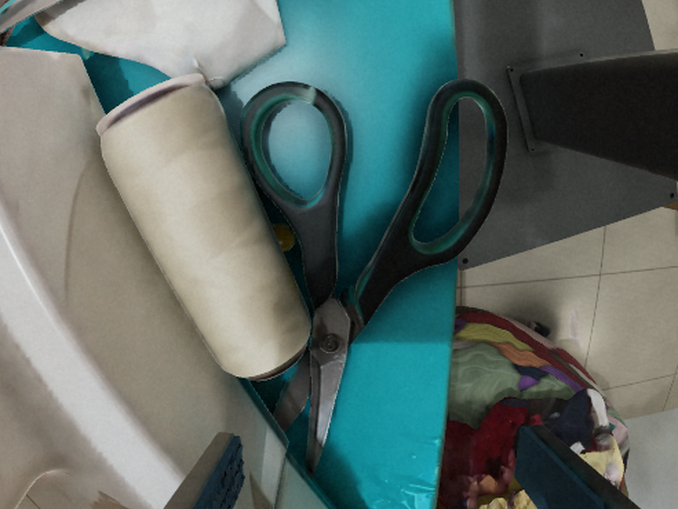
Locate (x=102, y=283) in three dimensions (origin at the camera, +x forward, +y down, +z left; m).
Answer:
(0.142, 0.010, 0.086)

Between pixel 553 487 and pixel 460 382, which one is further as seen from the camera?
pixel 460 382

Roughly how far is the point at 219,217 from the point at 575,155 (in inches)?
32.69

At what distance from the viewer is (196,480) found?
99 millimetres

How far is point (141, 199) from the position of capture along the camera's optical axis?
0.152m

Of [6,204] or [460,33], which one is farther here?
[460,33]

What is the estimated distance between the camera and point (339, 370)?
8.53 inches

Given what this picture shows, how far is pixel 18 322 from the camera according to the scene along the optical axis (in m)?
0.115

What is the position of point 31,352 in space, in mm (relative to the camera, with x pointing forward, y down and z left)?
(118, 32, 104)

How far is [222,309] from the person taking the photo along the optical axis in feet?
0.545

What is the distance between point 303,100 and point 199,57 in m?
0.053

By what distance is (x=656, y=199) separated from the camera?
31.06 inches

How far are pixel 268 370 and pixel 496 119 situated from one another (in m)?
0.144

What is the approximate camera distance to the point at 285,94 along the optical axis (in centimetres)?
16.9

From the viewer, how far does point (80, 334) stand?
0.121 meters

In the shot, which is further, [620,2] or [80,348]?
[620,2]

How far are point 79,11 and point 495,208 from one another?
0.794 m

